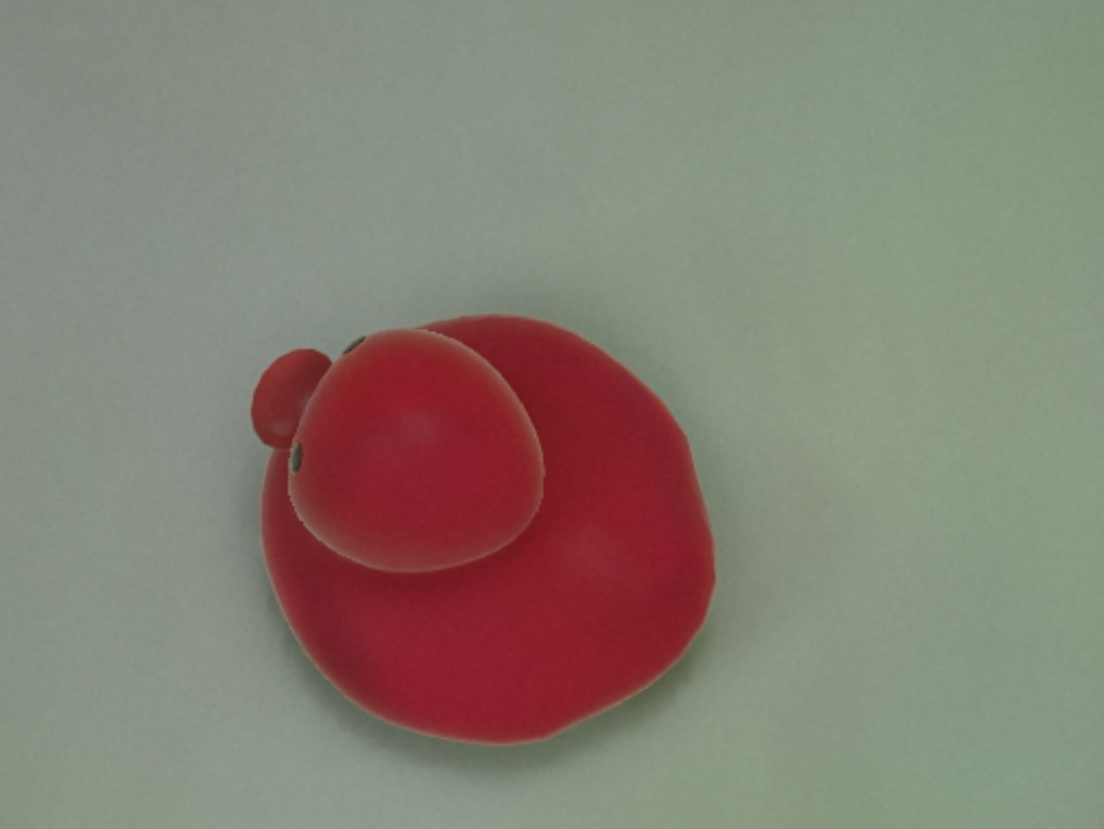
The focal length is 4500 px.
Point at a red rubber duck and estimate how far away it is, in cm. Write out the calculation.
Pixel: (457, 446)
Endpoints: (268, 574), (699, 488)
Size in the image = sqrt((699 - 268)^2 + (574 - 488)^2) = 439 px
Actual size: about 5.0 cm
Depth = focal length * actual size / size in the image = 4500 * 5.0 / 439 = 51.3 cm
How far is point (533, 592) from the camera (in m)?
0.499
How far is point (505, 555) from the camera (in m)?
0.498
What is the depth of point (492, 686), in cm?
50.2
